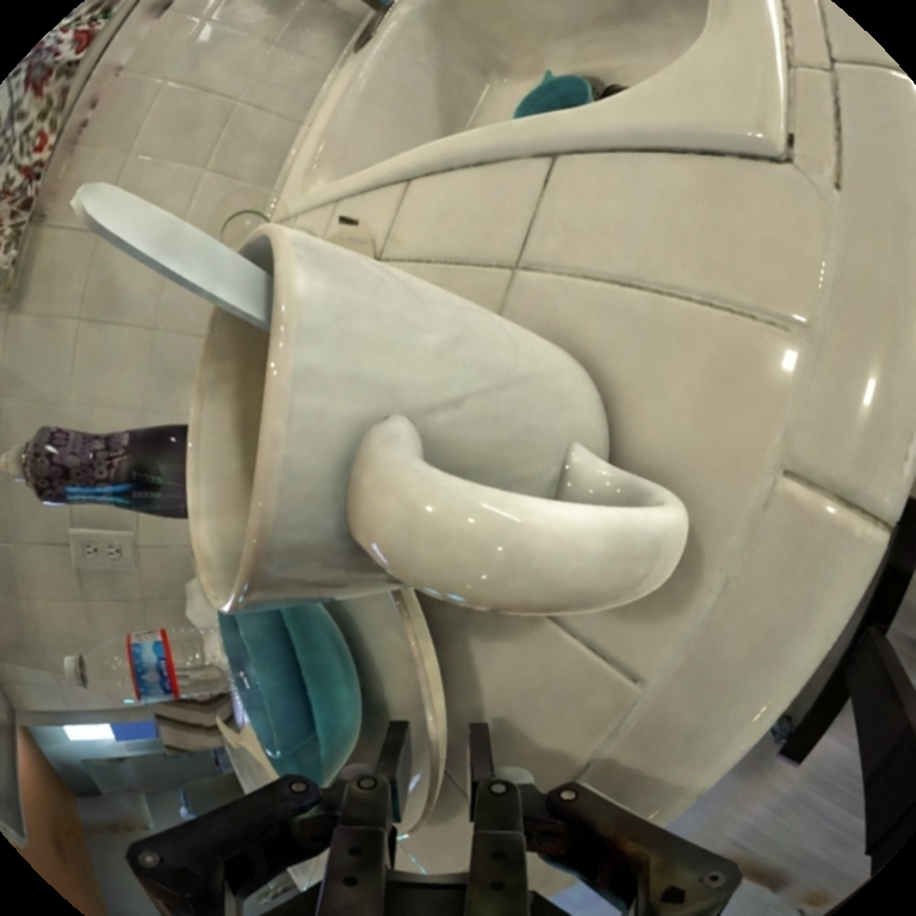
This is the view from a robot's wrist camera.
my fingertips and the purple dish soap bottle at pixel <74, 469>: how far apart?
The fingertips are 29.0 centimeters from the purple dish soap bottle at pixel <74, 469>.
how far should the hand go to the side and up or down to be in front of point <350, 198>
I'd say 7.8 centimeters left and 32.2 centimeters up.
Give the lateral move that would center the gripper on the clear water bottle at pixel <121, 657>.
Approximately 26.6 centimeters left.
Give the lateral move that would center the gripper on point <66, 458>.
From here, 26.6 centimeters left.
What's the horizontal offset of point <407, 845> from the tool tip in this view?
Something like 2.6 centimeters left.
